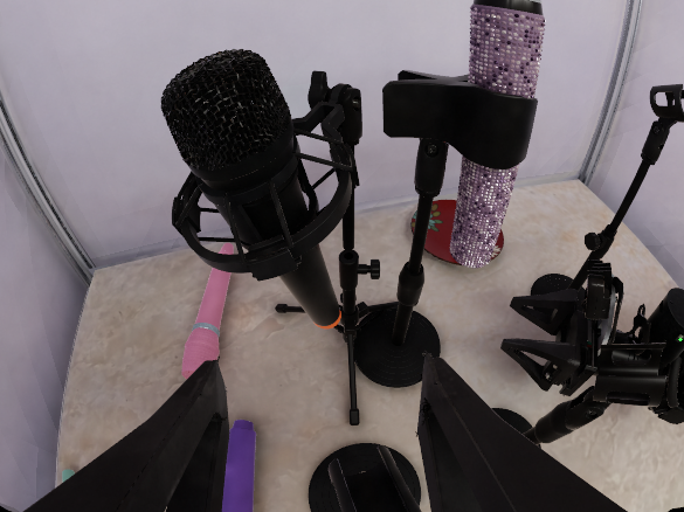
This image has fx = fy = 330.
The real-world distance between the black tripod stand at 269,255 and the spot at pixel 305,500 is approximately 11.5 in.
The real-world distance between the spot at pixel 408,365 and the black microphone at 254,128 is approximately 13.2 in.
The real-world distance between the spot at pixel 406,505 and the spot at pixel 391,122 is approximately 8.0 in.
